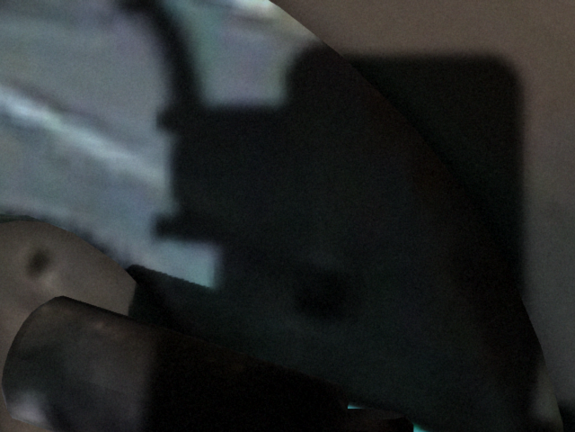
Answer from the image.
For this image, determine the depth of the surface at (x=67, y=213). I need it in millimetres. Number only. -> 134
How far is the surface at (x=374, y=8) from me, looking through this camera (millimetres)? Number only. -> 147
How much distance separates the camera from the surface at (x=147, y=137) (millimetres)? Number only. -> 133
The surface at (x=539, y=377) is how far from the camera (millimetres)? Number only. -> 120
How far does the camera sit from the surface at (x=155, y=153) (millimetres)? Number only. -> 133
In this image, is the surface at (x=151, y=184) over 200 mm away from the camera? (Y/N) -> N
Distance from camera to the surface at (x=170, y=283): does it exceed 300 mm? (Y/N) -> N
